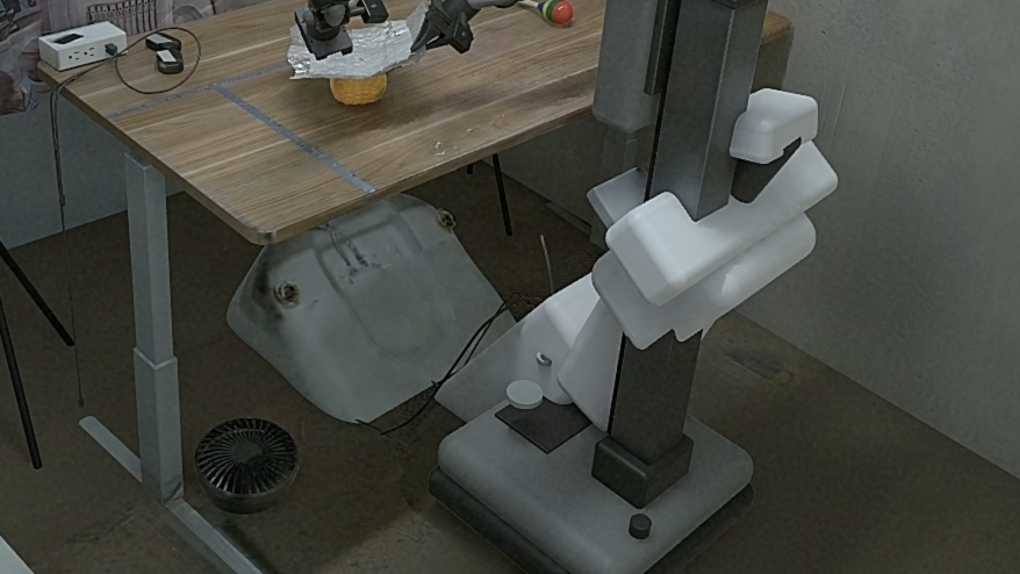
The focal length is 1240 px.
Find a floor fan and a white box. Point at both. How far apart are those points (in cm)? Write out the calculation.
Floor fan: pixel (250, 467), depth ≈ 248.5 cm
White box: pixel (87, 47), depth ≈ 230.1 cm
Gap in the image plane ≈ 87.2 cm
Depth gap = 248.5 - 230.1 = 18.4 cm
Total distance = √(gap in the image plane² + depth gap²) = √(87.2² + 18.4²) = 89.1 cm
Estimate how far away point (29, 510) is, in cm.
243.6
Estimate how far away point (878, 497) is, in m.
2.717
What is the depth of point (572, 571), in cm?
225.7
